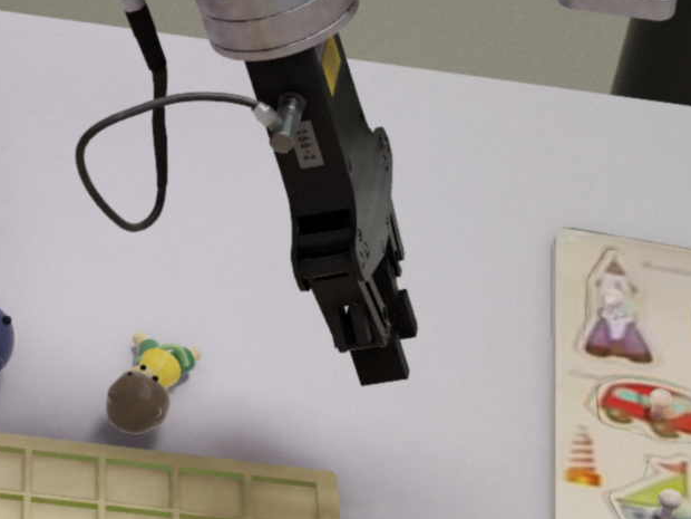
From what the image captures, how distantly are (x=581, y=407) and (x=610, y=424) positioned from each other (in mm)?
15

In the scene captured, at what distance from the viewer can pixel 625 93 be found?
2.00 metres

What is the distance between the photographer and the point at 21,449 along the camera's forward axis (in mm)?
1513

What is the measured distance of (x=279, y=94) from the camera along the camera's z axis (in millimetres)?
1398

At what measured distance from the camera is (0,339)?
1534 millimetres

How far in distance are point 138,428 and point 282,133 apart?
0.20 m

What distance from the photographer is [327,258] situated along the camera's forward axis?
1412 millimetres

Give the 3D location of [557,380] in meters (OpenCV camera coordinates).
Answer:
(0.088, 0.050, 1.616)

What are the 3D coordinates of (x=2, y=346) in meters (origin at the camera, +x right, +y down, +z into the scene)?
(-0.136, 0.034, 1.536)

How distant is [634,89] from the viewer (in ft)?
6.52

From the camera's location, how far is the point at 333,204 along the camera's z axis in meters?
1.42

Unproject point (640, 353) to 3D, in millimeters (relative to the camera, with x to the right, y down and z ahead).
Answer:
(125, 40, 1642)

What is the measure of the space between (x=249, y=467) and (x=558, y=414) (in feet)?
0.47

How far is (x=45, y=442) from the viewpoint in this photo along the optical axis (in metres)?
1.52

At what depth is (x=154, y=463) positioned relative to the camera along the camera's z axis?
4.989 feet
